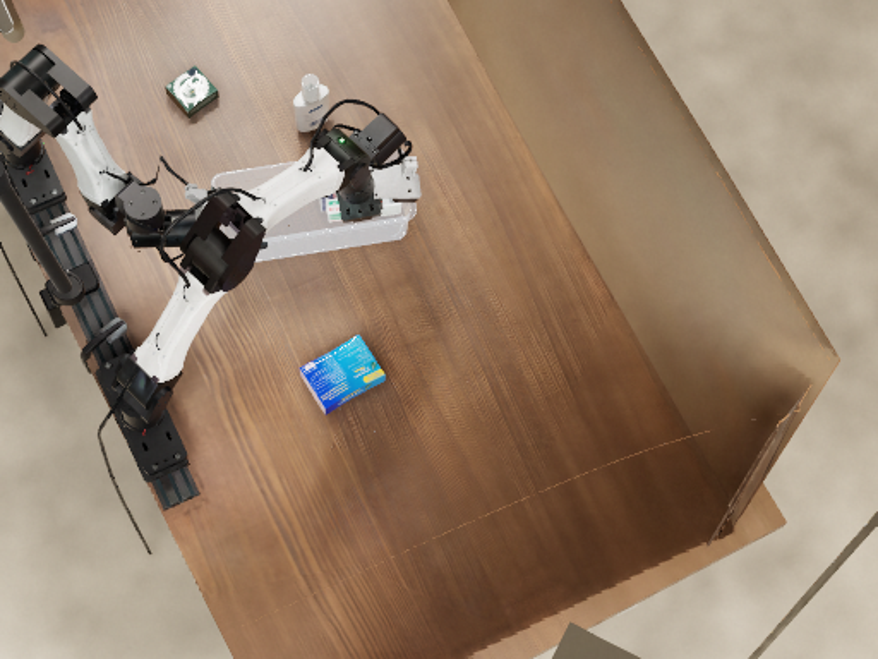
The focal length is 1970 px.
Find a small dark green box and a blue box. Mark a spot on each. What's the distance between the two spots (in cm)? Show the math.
Small dark green box: pixel (191, 96), depth: about 329.8 cm
Blue box: pixel (343, 371), depth: about 312.6 cm
Gap across the image: about 52.6 cm
Depth gap = 329.8 - 312.6 = 17.2 cm
Straight-line distance = sqrt(gap across the image^2 + depth gap^2) = sqrt(52.6^2 + 17.2^2) = 55.3 cm
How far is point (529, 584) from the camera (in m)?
3.045
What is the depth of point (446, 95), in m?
3.345
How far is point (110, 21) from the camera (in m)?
3.375
